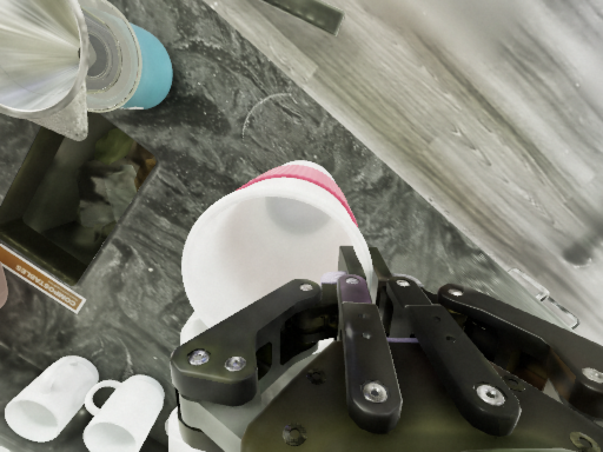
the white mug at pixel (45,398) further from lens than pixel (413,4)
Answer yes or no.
No
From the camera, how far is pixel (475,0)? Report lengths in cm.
105.6 cm
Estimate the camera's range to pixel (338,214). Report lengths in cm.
13.8 cm
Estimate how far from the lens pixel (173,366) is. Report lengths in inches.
3.2 in
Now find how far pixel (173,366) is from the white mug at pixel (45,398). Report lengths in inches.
20.2 in
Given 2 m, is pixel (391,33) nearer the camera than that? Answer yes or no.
Yes
